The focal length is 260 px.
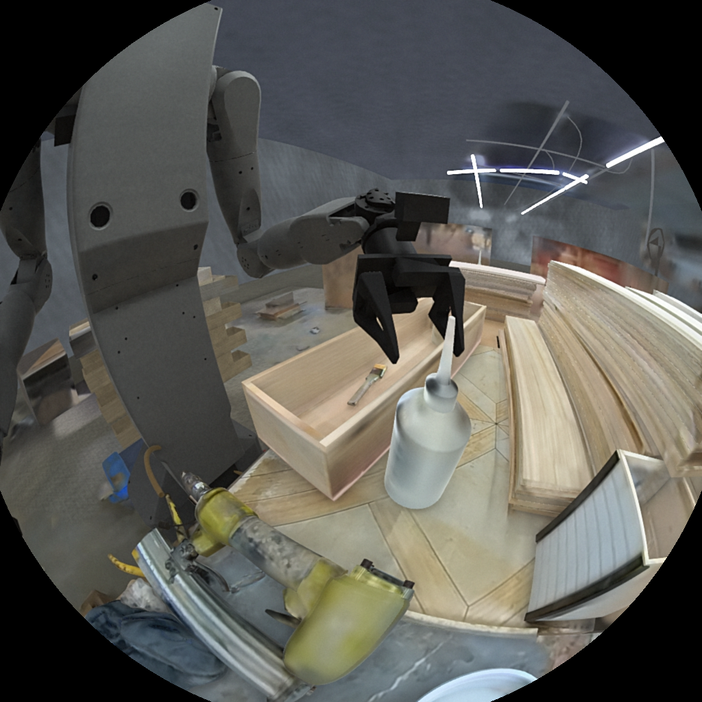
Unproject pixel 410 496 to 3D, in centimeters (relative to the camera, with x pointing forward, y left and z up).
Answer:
(23.8, -6.2, -15.2)

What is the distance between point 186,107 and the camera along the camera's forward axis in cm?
17.9

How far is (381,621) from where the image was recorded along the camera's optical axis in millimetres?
105

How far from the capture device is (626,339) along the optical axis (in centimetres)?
18.6

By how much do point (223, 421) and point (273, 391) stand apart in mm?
193

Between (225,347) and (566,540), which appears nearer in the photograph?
(566,540)

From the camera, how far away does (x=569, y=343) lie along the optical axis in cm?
36.5

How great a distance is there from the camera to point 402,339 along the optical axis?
593 mm

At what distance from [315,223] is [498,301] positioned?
2.091 ft

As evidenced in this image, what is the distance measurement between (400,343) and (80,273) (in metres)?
0.594

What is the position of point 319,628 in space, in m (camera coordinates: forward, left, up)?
(0.104, 0.022, -0.190)

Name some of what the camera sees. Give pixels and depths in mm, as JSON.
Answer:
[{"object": "white slatted box", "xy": [576, 541], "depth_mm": 117}, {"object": "white glue bottle", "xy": [410, 465], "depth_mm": 217}, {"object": "wooden blocks", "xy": [217, 318], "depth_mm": 1543}]

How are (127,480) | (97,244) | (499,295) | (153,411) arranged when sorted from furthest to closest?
1. (127,480)
2. (499,295)
3. (153,411)
4. (97,244)

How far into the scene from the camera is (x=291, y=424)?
0.820ft

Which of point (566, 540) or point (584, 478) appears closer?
point (566, 540)

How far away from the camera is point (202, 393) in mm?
399

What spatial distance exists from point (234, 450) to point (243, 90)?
29.07 inches

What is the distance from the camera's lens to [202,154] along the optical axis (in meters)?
0.235
